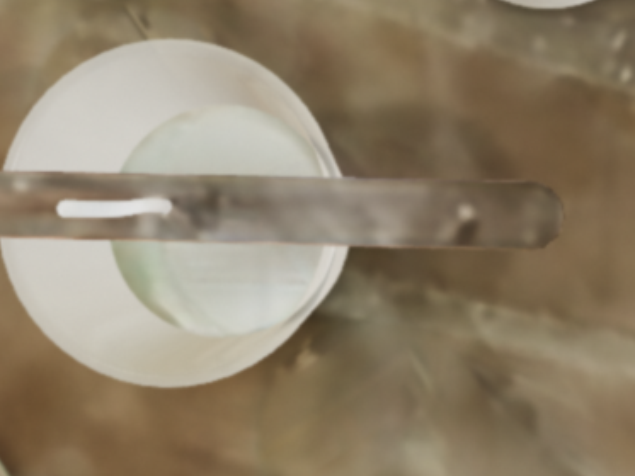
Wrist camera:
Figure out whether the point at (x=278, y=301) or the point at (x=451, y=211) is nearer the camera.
the point at (x=451, y=211)

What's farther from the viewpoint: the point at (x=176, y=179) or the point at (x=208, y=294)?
the point at (x=208, y=294)

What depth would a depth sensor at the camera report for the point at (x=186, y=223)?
about 0.196 metres

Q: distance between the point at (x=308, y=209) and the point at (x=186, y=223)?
about 0.020 metres

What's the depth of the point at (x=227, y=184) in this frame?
about 0.196 metres

